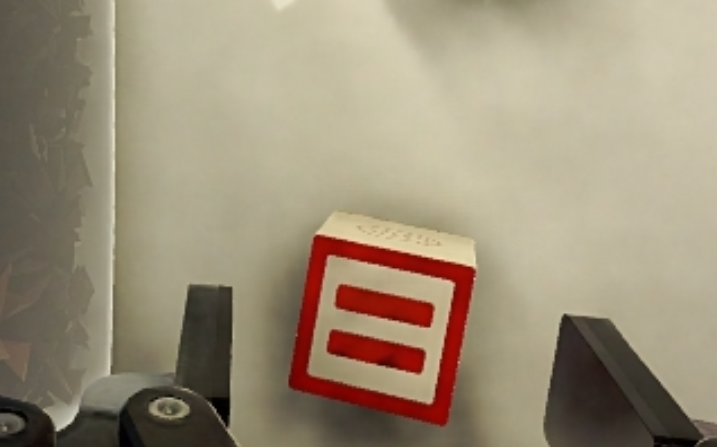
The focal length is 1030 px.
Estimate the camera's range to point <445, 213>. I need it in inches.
About 8.5 inches.
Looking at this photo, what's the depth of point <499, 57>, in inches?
About 8.3 inches.
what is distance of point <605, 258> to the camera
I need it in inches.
About 8.5 inches.
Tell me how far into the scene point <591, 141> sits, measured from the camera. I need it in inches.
About 8.4 inches.
